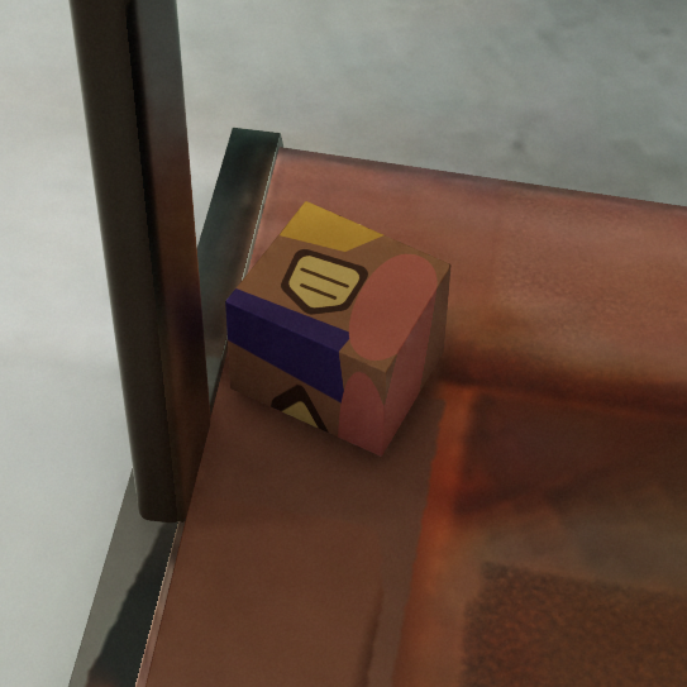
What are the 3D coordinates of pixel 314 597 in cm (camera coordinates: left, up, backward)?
(1.4, -12.0, -98.2)

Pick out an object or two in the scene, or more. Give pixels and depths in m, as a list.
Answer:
- toy carton (348, 335): 0.977 m

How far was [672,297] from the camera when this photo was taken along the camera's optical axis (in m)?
1.086

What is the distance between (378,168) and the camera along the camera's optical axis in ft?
3.720

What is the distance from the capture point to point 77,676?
37.44 inches

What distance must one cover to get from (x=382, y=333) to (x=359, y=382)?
2.6 centimetres

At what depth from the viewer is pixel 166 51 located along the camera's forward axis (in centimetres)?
79.2

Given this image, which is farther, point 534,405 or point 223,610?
point 534,405

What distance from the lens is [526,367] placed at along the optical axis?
105.9cm

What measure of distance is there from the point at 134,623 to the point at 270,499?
0.304 feet

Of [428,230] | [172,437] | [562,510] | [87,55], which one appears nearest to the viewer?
[87,55]

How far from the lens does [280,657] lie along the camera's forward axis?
3.164ft

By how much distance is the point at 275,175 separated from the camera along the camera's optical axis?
3.708ft

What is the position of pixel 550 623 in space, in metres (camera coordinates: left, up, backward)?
(-0.098, -0.131, -0.975)

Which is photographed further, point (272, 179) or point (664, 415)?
point (272, 179)

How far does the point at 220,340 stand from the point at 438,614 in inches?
7.36

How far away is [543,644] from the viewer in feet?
3.179

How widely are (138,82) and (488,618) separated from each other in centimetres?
34.9
